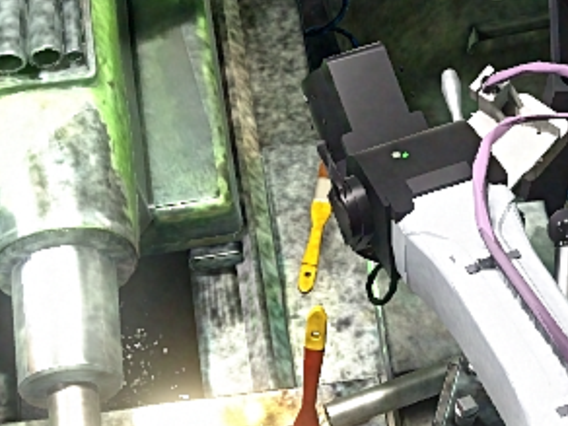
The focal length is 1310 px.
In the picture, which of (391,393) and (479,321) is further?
(391,393)

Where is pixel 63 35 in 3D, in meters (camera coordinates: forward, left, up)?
(0.974, 0.164, 0.132)

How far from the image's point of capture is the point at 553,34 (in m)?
1.193

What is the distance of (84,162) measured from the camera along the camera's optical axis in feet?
3.033

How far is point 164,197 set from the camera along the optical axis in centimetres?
113.1

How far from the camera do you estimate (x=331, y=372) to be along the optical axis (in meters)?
1.086

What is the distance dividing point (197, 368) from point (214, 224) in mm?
580

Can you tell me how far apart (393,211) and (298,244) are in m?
0.467

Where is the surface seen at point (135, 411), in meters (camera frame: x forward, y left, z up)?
(1.023, 0.117, -0.156)

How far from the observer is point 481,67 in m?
1.807

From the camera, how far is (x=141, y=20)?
4.040 ft

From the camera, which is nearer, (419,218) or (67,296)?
(419,218)

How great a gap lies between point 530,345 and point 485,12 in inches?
49.46

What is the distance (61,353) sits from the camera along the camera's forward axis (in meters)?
0.869

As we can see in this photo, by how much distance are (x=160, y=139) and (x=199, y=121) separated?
39mm

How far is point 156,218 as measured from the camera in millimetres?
1136

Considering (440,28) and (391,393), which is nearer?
(391,393)

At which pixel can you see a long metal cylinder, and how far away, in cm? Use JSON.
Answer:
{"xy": [71, 55], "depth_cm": 95.7}
